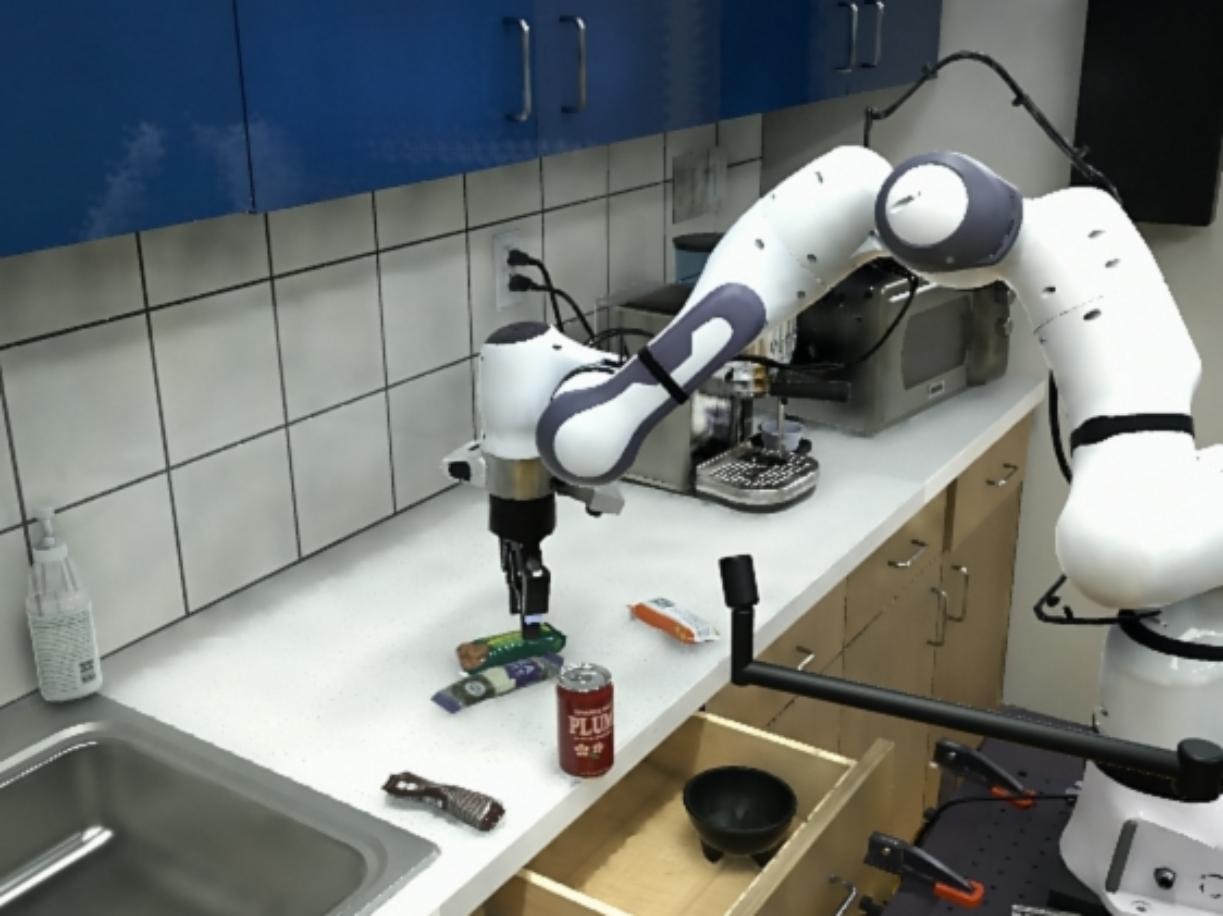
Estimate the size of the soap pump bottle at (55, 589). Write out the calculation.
True size ≈ 22.7 cm
Edge pixels: (41, 505), (73, 698)
Size in pixels = √((73 − 41)² + (698 − 505)²) = 196 px
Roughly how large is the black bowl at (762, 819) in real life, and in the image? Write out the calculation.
True size ≈ 11.2 cm
Edge pixels: (685, 810), (791, 820)
Size in pixels = √((791 − 685)² + (820 − 810)²) = 106 px
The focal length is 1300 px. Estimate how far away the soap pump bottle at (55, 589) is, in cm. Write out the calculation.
Depth = focal length × true size ÷ size in pixels = 1300 × 22.7 ÷ 196 = 150.6 cm
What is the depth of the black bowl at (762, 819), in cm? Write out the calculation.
Depth = focal length × true size ÷ size in pixels = 1300 × 11.2 ÷ 106 = 137.4 cm
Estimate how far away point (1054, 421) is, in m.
1.122
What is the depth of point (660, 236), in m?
2.491
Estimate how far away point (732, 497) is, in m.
1.941
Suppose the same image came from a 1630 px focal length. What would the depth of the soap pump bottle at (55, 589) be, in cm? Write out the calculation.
Depth = focal length × true size ÷ size in pixels = 1630 × 22.7 ÷ 196 = 188.8 cm
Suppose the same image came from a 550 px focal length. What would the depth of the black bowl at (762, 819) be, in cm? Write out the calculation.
Depth = focal length × true size ÷ size in pixels = 550 × 11.2 ÷ 106 = 58.1 cm
